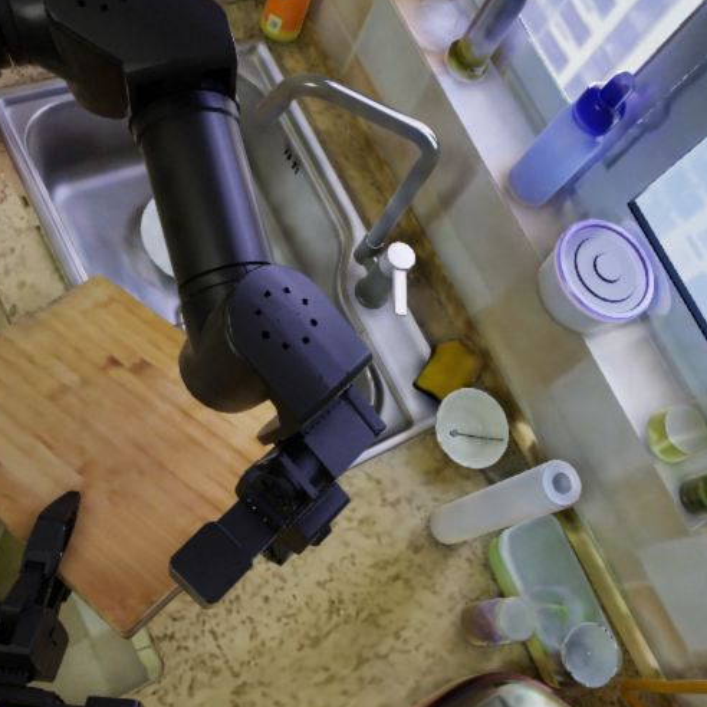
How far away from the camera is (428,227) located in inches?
49.85

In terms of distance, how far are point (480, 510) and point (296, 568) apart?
0.834 feet

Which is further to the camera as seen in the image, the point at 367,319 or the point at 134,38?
the point at 367,319

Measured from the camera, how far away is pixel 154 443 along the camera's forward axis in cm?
87.1

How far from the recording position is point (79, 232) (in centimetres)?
133.6

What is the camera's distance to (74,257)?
1.112 metres

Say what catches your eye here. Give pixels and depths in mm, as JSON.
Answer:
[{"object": "steel tap spout", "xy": [286, 89], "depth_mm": 901}, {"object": "spray bottle", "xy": [706, 416], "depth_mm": 931}, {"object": "blue bottle", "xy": [592, 112], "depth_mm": 931}, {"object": "small white bowl", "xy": [469, 420], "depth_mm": 1194}, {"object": "round food container", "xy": [589, 269], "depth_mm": 984}]

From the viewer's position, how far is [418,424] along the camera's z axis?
1.178 meters

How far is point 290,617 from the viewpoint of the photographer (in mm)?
1030

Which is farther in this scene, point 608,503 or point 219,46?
point 608,503

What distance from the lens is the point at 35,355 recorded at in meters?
0.946

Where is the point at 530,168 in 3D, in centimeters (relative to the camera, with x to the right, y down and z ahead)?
(22.7, -23.5, 103.9)

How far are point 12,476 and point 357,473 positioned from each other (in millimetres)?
461

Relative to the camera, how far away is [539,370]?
114.9 centimetres

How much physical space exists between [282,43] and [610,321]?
73.3 centimetres

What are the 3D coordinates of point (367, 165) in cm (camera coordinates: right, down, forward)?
(2.2, -30.1, 131.4)

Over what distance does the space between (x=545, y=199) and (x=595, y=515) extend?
452mm

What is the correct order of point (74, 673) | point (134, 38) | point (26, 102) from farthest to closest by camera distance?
point (74, 673) → point (26, 102) → point (134, 38)
